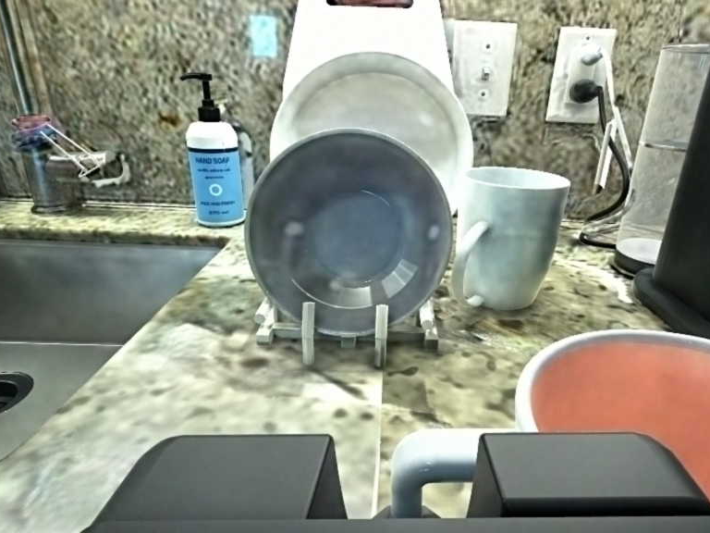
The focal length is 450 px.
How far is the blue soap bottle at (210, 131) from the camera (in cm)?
53.5
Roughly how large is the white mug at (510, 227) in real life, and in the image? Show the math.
Actual span ≈ 13.7 cm
Opposite edges: (504, 309), (515, 168)
Span in pixels = sqrt((515 - 504)^2 + (309 - 168)^2) = 141 px
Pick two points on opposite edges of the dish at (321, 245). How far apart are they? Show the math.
Actual span ≈ 14.6 cm
Opposite edges: (348, 127), (348, 336)
Span in pixels = 336 - 127 = 209 px
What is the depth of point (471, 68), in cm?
59.3
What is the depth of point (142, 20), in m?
0.57
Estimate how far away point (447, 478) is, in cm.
11.6
